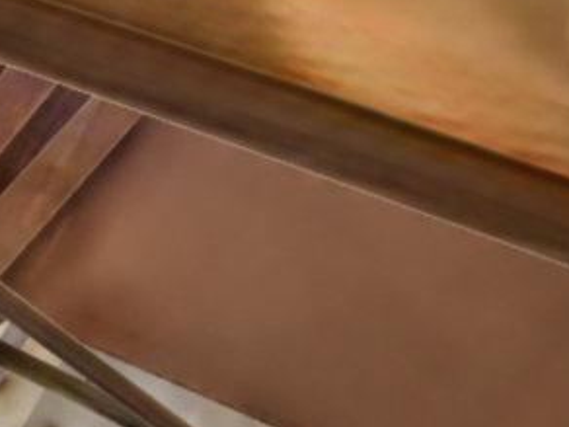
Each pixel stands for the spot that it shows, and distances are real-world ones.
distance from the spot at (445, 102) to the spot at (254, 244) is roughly 0.315 m
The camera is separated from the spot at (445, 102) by 0.137 m.
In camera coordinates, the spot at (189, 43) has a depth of 0.151 m.
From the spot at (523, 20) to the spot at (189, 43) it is 0.047 m.
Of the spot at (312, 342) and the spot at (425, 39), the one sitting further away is the spot at (312, 342).
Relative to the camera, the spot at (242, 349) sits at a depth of 0.424 m.
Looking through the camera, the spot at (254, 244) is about 0.449 m away.
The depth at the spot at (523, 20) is 0.135 m.
